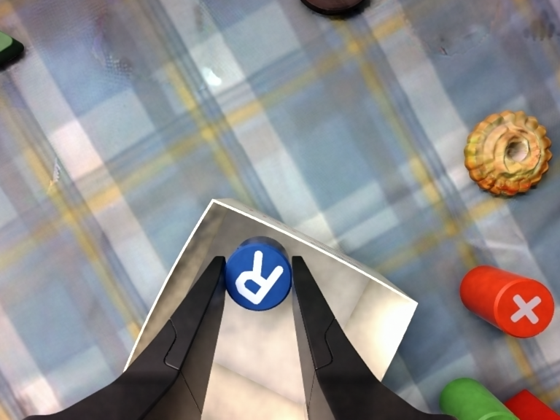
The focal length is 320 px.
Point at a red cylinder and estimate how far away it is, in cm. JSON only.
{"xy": [523, 296], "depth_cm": 14.6}
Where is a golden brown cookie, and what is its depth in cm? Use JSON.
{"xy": [499, 147], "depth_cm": 16.4}
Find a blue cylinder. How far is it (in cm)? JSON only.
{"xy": [262, 260], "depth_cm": 12.9}
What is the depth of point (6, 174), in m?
0.174
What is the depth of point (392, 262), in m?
0.176
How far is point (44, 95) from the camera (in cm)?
17.3
